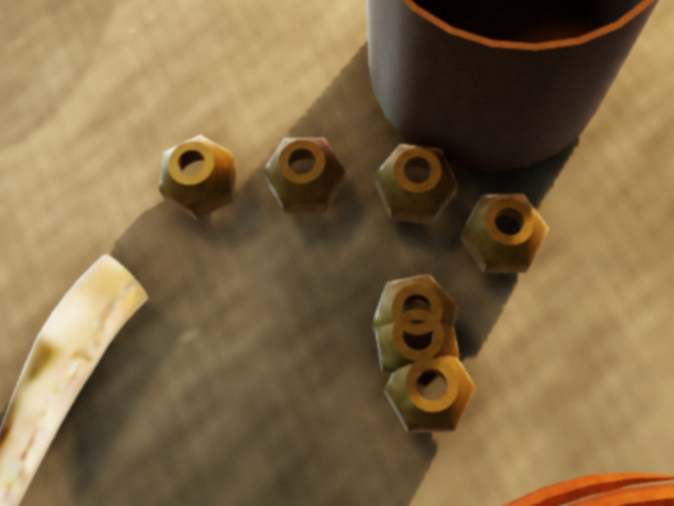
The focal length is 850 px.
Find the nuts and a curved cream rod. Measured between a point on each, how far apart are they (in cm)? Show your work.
Nuts: at (414, 346), depth ~ 20.7 cm
Curved cream rod: at (23, 448), depth ~ 20.3 cm
Offset across the image ~ 9.6 cm
Depth offset = 20.7 - 20.3 = 0.4 cm
Straight-line distance = sqrt(offset across the image**2 + depth offset**2) = sqrt(9.6**2 + 0.4**2) = 9.6 cm
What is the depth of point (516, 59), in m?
0.17
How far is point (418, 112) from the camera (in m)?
0.22
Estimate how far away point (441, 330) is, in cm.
20.4
